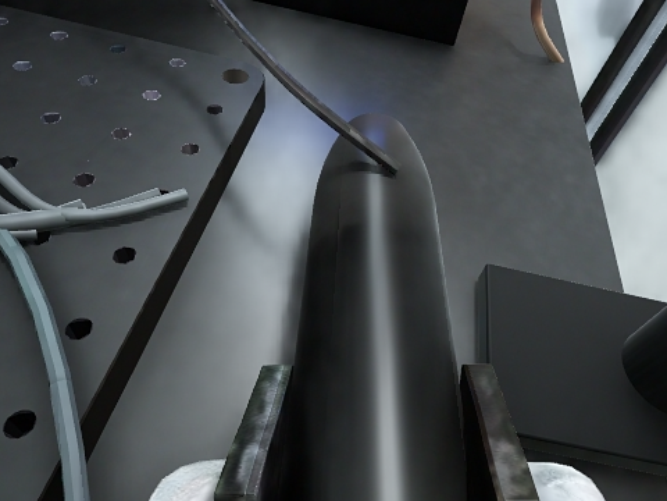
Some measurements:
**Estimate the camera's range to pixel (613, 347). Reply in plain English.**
In camera coordinates, pixel (613, 347) has a depth of 14.8 cm.

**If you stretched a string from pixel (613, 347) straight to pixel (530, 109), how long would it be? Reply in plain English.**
From pixel (613, 347) to pixel (530, 109) it is 14.8 cm.

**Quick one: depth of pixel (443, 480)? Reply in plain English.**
Measured from the camera, pixel (443, 480) is 8.3 cm away.

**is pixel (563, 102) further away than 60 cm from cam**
no

